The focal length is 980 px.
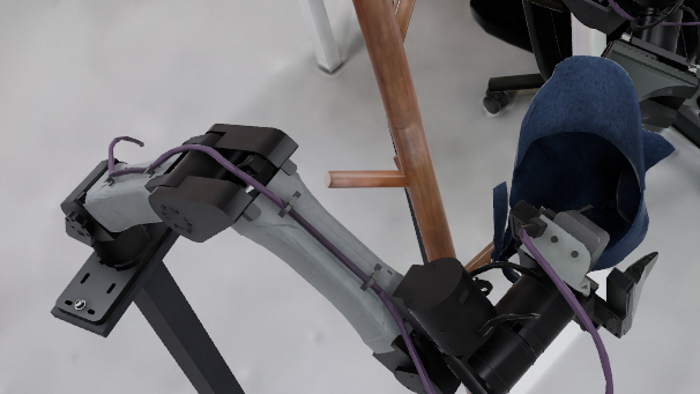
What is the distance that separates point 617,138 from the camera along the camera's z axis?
2.962 ft

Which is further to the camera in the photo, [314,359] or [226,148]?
[314,359]

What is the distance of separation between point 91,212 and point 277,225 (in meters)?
0.322

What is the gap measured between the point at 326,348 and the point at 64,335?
648mm

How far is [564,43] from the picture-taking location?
202.2 cm

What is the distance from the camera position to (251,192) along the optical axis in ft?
2.733

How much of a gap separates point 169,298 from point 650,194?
4.547 feet

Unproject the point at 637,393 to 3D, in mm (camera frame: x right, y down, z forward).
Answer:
(589, 403, 1990)

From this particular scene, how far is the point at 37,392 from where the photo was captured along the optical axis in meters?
2.298

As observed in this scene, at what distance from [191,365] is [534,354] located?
691mm

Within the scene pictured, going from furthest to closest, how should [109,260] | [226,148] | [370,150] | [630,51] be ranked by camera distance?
[370,150]
[109,260]
[630,51]
[226,148]

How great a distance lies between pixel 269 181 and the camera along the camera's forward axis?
82.6 centimetres

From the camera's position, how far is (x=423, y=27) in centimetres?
280.0

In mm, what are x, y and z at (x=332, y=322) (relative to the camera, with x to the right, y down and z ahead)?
(-40, 287, 2248)

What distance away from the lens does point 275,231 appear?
2.702ft

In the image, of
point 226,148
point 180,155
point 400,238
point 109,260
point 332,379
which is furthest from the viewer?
point 400,238

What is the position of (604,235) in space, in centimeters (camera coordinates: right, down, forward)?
(19.9, 3.0, 75.8)

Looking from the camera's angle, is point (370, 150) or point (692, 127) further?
point (370, 150)

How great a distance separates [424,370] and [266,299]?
1.514 meters

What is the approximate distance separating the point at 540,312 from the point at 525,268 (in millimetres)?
39

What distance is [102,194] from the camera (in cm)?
103.1

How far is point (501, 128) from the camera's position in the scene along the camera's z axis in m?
2.504

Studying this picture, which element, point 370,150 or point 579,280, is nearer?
point 579,280
